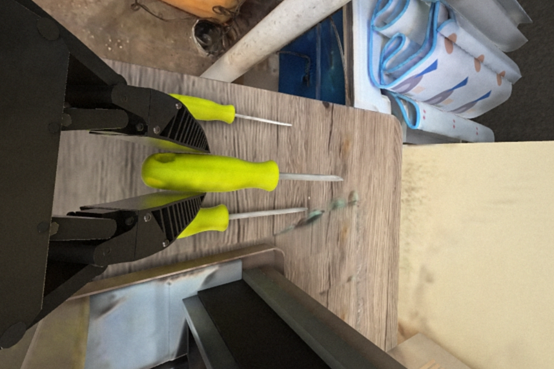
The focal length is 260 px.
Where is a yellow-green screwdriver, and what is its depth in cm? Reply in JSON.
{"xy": [185, 168], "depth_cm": 16.0}
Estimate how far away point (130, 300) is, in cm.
20.1
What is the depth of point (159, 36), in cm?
83.8
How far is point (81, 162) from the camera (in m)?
0.19
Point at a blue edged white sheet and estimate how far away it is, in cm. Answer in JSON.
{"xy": [453, 51], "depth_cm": 49.7}
